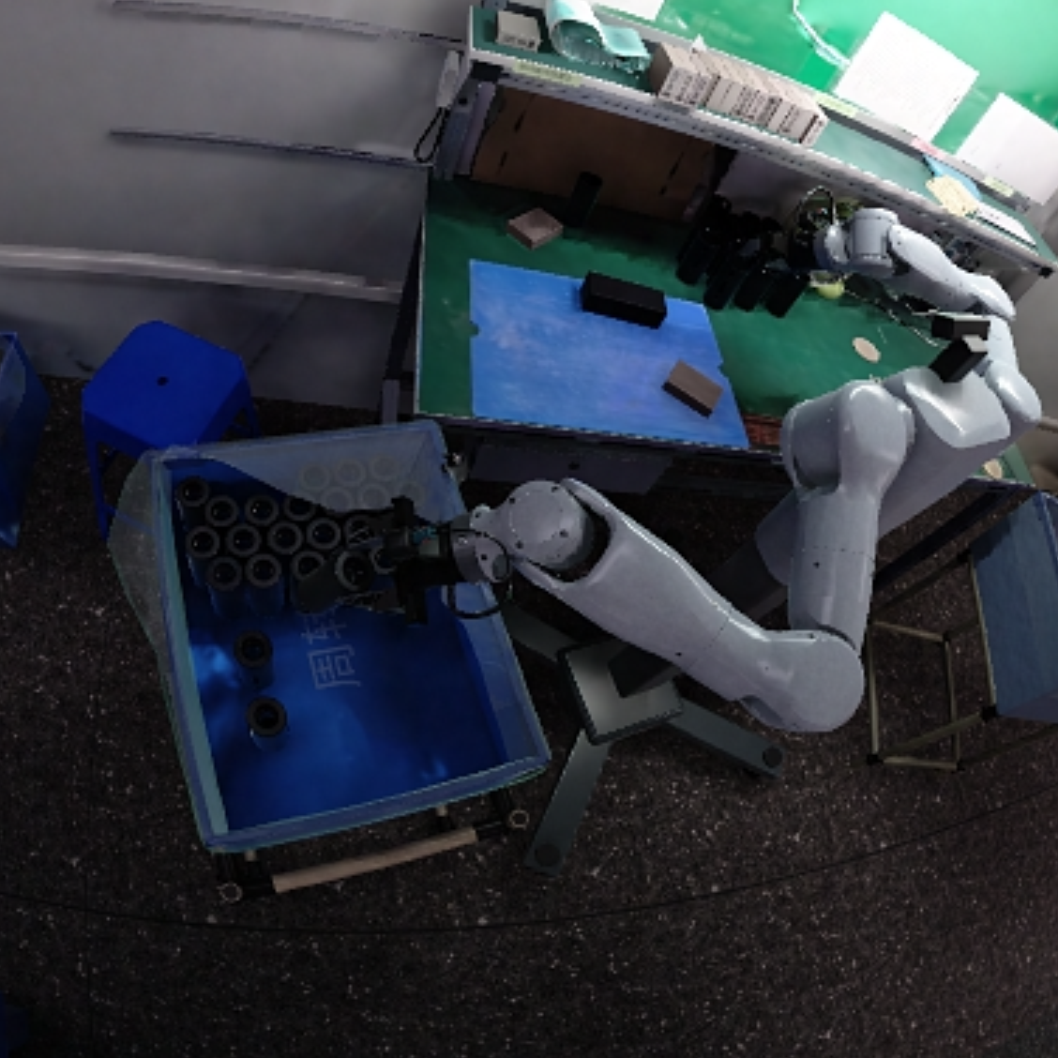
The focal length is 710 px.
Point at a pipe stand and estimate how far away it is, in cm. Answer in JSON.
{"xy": [505, 817], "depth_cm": 100.7}
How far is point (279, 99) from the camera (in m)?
1.219
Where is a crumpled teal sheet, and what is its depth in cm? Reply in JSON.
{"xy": [609, 46], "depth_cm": 103.0}
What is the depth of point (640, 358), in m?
1.249
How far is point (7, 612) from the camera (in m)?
1.347
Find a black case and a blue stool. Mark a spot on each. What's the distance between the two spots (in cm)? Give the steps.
Black case: at (617, 302), depth: about 125.1 cm
Blue stool: at (147, 392), depth: about 127.5 cm
Difference across the image: about 96.5 cm
Depth difference = 127.5 - 125.1 = 2.4 cm
Distance = sqrt(difference across the image^2 + depth difference^2) = sqrt(96.5^2 + 2.4^2) = 96.5 cm
